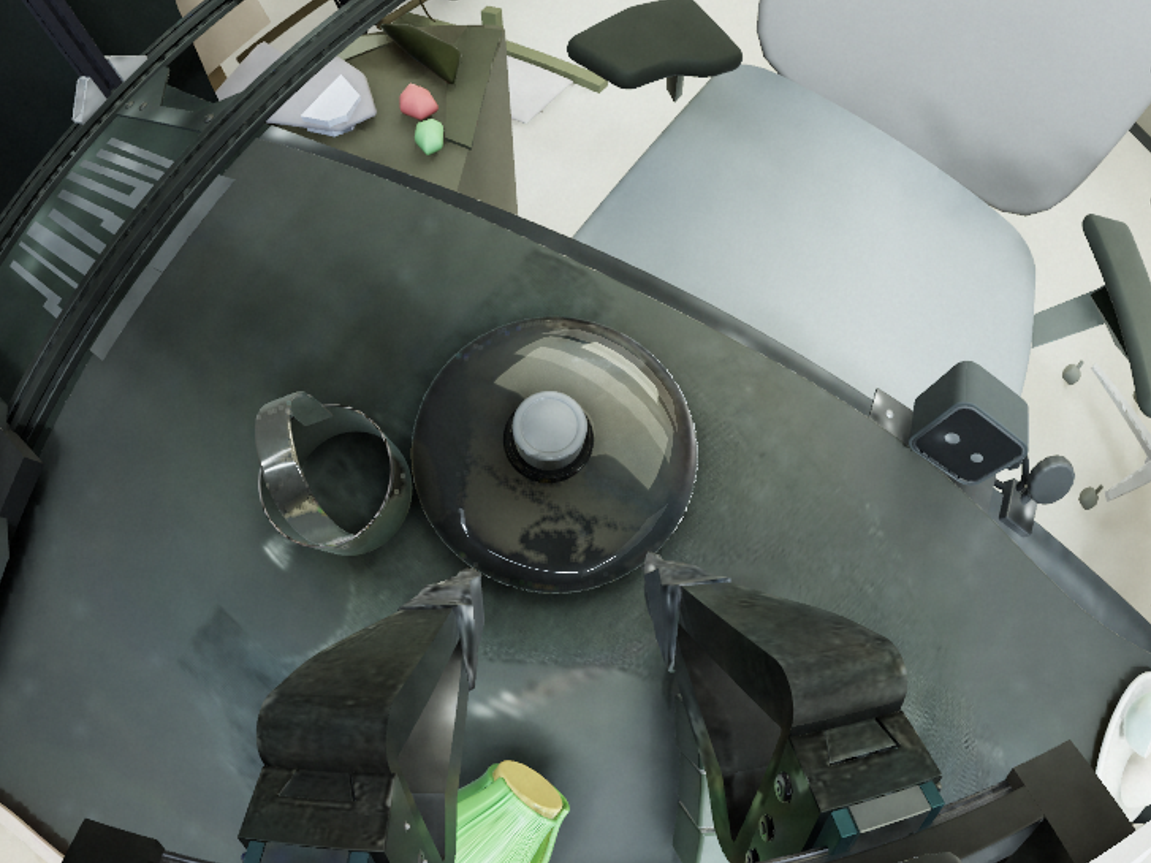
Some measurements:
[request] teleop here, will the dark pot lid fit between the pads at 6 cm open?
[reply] no
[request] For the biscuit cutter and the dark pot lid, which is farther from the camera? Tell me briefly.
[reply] It would be the dark pot lid.
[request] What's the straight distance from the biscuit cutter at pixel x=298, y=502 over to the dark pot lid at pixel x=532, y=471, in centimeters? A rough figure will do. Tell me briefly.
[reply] I get 9 cm.
